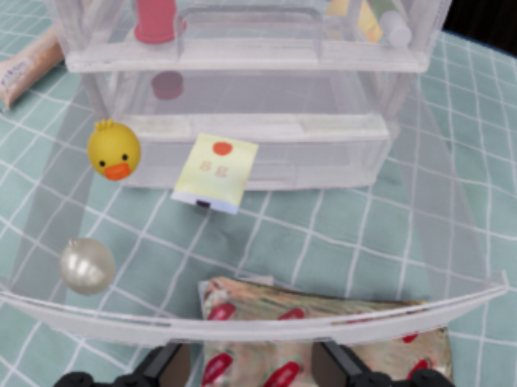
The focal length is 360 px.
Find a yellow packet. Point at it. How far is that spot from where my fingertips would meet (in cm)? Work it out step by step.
Where the fingertips would meet: pixel (251, 355), depth ≈ 14.4 cm
Yellow packet: pixel (198, 183), depth ≈ 19.4 cm
Ahead = object depth − fingertip depth = 19.4 − 14.4 = 5.0 cm
Right of the fingertips ≈ -2.8 cm
Down from the fingertips ≈ -7.4 cm
Total distance = √(ahead² + right² + down²) = √(5.0² + (-2.8)² + (-7.4)²) = 9.4 cm
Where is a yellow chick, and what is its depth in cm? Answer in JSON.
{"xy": [115, 144], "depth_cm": 18.6}
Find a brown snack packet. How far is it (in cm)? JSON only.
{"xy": [41, 59], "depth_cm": 35.8}
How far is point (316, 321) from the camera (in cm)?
11.1
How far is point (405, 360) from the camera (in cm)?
16.1
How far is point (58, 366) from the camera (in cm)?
19.4
